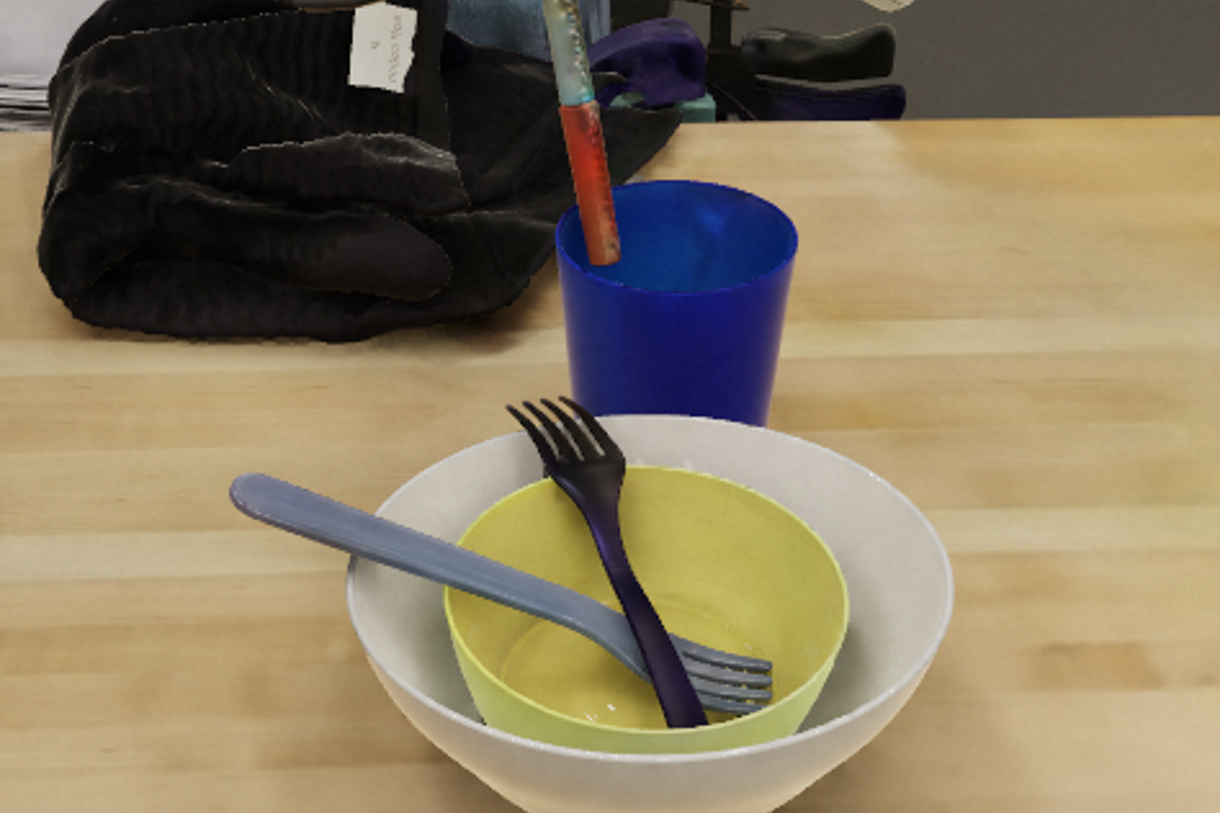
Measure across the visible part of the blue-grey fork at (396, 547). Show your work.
Real span ≈ 12.8 cm
Endpoints: (234, 479), (637, 648)
Span in pixels = √((637 - 234)² + (648 - 479)²) = 437 px
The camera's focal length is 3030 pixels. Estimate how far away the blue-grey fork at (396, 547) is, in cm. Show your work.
Distance = focal length · real span / span in pixels = 3030 · 12.8 / 437 = 88.8 cm
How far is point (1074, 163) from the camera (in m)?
1.30
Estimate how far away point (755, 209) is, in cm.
105.6
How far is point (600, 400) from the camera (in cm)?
102.3
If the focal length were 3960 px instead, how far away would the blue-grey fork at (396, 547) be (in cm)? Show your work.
Distance = focal length · real span / span in pixels = 3960 · 12.8 / 437 = 116.0 cm
